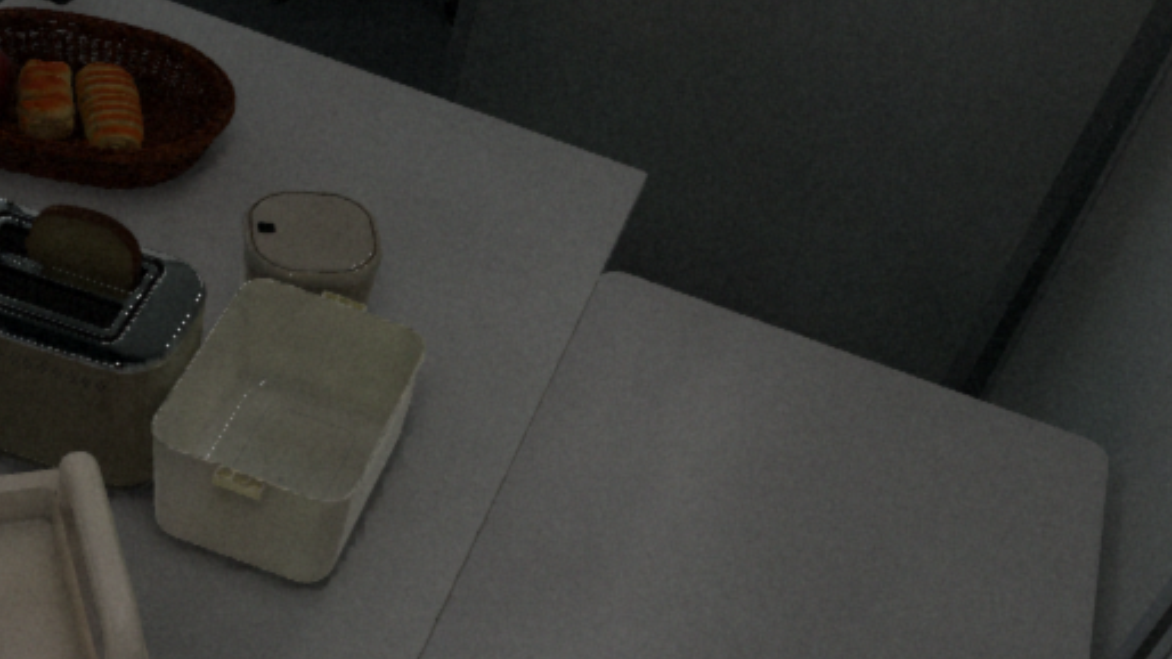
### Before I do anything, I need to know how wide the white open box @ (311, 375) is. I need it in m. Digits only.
0.20

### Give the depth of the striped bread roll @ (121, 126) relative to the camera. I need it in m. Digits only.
1.91

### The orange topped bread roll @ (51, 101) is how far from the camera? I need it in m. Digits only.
1.91

